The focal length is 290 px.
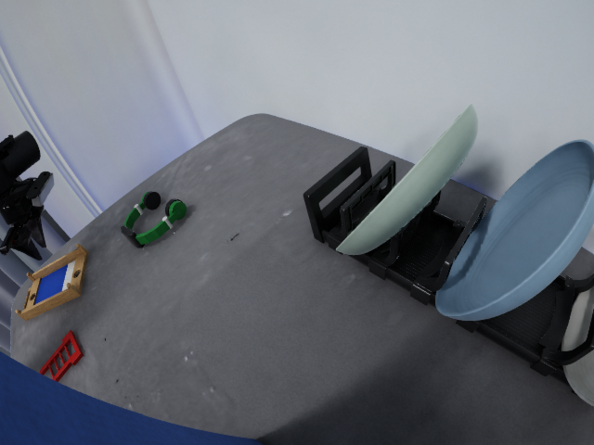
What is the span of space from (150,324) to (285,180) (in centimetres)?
29.8

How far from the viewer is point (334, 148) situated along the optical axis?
1.658ft

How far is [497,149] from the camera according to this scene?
1.000 ft

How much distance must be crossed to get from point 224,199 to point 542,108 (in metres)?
0.469

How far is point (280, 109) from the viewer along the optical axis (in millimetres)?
630

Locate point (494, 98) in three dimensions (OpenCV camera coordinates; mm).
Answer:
(229, -144, 267)

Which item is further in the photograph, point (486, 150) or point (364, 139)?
point (364, 139)

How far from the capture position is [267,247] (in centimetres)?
38.0

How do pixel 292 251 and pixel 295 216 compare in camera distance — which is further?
pixel 295 216

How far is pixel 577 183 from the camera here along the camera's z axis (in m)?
0.165

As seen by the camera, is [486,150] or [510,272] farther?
[486,150]

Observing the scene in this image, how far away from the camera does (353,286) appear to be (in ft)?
1.027

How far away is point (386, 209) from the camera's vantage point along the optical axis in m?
0.194

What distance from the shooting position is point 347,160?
0.343 meters

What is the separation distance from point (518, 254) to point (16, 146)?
668 mm

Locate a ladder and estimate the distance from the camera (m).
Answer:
(77, 348), 0.312 m

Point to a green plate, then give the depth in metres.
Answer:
(412, 201), 0.190 metres

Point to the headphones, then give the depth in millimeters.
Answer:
(151, 203), 492 millimeters

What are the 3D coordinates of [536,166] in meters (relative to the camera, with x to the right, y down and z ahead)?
(0.250, -0.059, 0.231)

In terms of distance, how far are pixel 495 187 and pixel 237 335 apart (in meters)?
0.382
